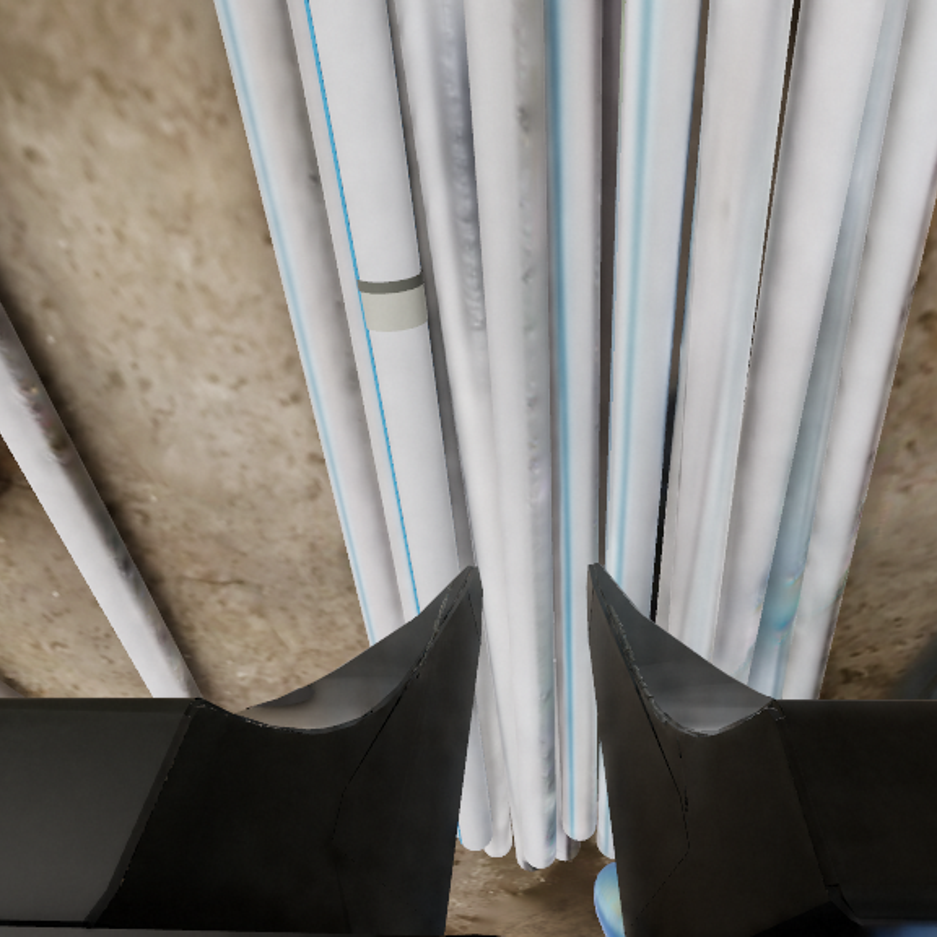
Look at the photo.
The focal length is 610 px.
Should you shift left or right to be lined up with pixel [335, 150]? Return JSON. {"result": "left"}
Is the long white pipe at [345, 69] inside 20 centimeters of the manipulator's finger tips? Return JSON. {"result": true}
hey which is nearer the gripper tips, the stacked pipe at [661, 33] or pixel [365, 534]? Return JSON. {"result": "pixel [365, 534]"}
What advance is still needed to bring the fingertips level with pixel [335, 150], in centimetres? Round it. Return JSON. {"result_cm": 7}
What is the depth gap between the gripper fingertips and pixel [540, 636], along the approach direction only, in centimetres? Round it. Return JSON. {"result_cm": 2}
